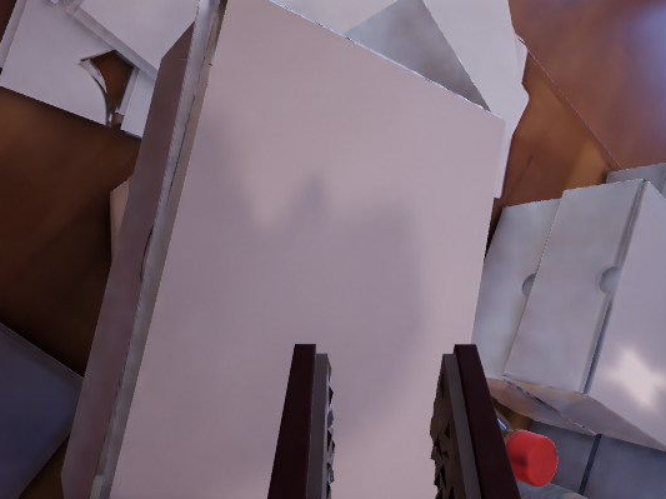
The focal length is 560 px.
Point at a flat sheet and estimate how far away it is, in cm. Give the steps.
Location: (43, 55)
Edge pixels: (53, 106), (83, 24)
Size in the image = sqrt((83 - 53)**2 + (106 - 24)**2) = 87 px
Actual size ~ 5.4 cm
Depth = focal length * actual size / size in the image = 560 * 5.4 / 87 = 34.8 cm
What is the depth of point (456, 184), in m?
0.21
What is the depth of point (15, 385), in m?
0.31
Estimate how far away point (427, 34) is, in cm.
22.0
